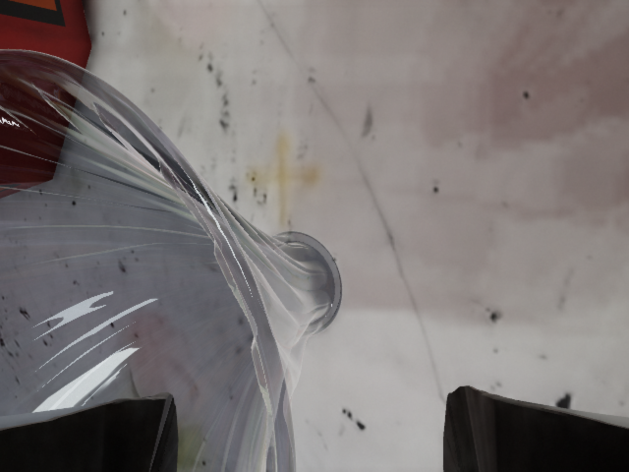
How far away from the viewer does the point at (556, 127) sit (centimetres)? 12.4 centimetres.
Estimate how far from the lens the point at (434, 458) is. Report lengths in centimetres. 15.2 centimetres.
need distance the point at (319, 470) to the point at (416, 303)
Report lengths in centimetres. 6.5 centimetres.
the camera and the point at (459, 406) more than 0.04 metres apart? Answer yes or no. Yes.
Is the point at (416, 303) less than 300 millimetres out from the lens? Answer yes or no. Yes.
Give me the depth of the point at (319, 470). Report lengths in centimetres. 17.4 centimetres.
